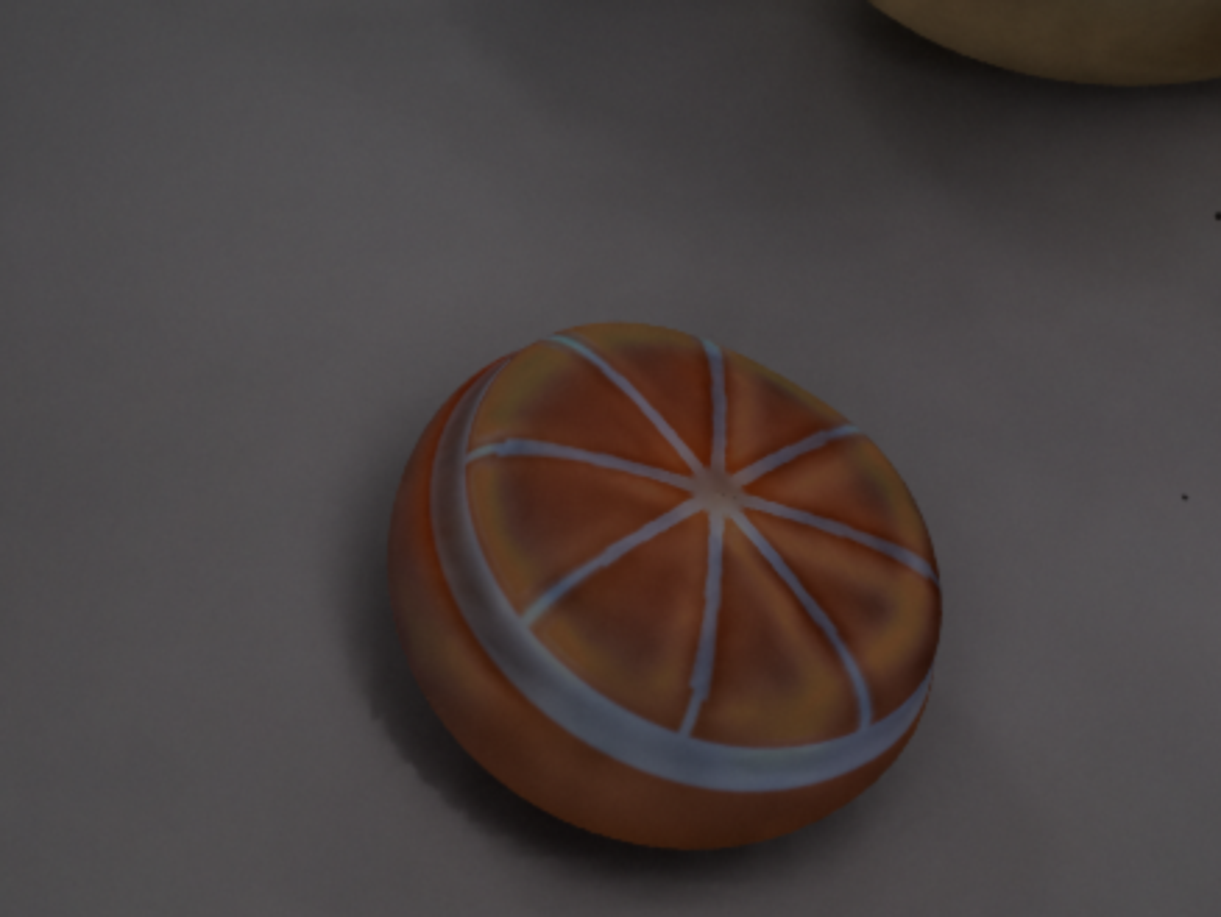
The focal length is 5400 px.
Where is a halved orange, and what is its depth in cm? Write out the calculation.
Location: (597, 480)
Edges: (407, 464), (919, 721)
Span in the image = sqrt((919 - 407)^2 + (721 - 464)^2) = 573 px
Physical span ≈ 6.1 cm
Depth = focal length * physical span / span in the image = 5400 * 6.1 / 573 = 57.5 cm
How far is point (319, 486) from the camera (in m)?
0.601
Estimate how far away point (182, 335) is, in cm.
60.8
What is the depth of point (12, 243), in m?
0.609
